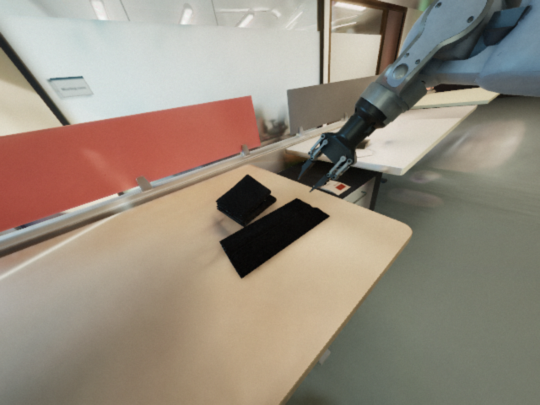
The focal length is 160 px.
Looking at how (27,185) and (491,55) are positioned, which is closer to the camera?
(491,55)

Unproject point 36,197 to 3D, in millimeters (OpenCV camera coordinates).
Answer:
(-942, -22, 631)

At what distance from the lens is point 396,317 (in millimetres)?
832

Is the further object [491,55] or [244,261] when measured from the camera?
[244,261]

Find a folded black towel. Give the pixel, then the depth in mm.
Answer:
(240, 205), 548 mm

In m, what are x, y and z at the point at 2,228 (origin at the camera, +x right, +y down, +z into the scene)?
(-1.044, 0.100, 0.609)

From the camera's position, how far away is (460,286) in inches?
35.49

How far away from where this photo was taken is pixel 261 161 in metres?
1.15

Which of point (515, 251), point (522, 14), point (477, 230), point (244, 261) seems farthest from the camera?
point (477, 230)

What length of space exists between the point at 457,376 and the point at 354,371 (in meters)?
0.40

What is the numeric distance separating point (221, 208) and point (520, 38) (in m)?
0.64

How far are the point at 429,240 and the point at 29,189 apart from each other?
2.25 m

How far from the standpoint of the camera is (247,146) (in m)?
1.08

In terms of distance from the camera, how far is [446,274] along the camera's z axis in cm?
96.5

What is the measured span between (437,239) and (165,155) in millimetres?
1919

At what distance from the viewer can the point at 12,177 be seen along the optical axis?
0.58 meters

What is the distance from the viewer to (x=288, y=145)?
4.057 feet

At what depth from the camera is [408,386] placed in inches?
25.23
